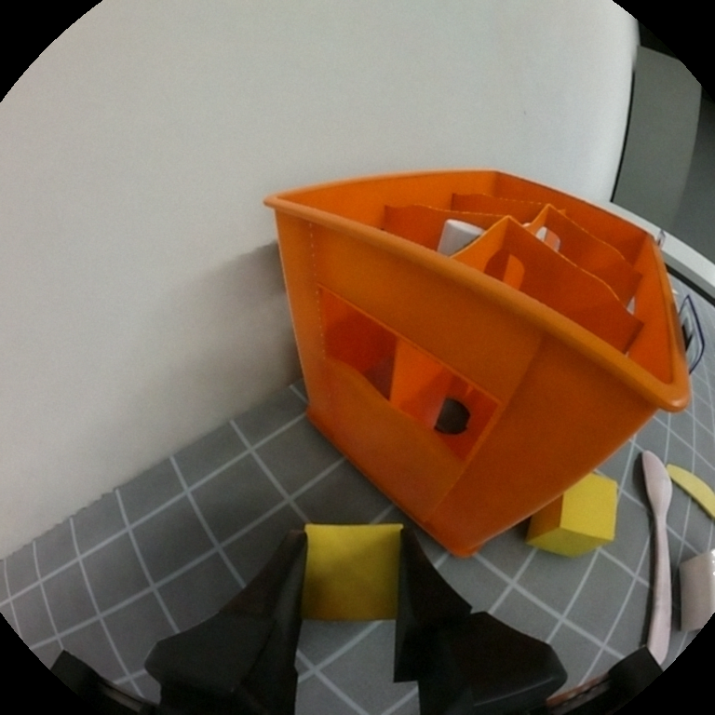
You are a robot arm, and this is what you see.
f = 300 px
From the orange cutlery holder located at column 350, row 310 to the pink spoon located at column 660, row 494 it is 24.2 cm.
Between the yellow cube located at column 352, row 559 and the yellow knife located at column 673, row 472, the nearer to the camera turns out to be the yellow cube.
The photo places the orange cutlery holder located at column 350, row 310 at a depth of 16.4 cm.
Between the pink spoon located at column 660, row 494 and the surface at column 185, row 136, the more distant from the lens is the pink spoon located at column 660, row 494.
The real-world distance between the yellow cube located at column 352, row 559 and the yellow knife located at column 673, row 472 is approximately 24.7 cm.
Looking through the camera, the surface at column 205, row 602 is about 10.0 cm away.
From the surface at column 185, row 136 to the surface at column 360, row 505 it is 19.3 cm.
The range from the camera to the surface at column 360, row 505 is 14.4 cm.
